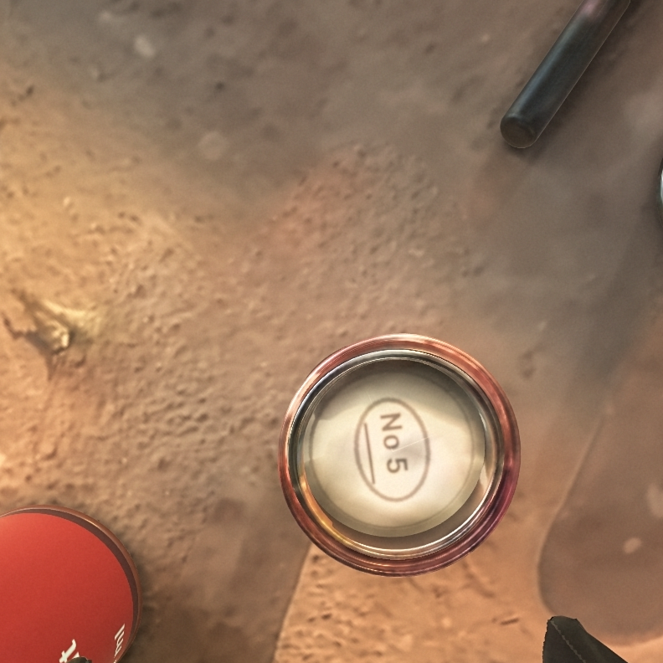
- What's the actual width across the small paint can at (397, 444)? In inches, please. Digits only.
= 3.1
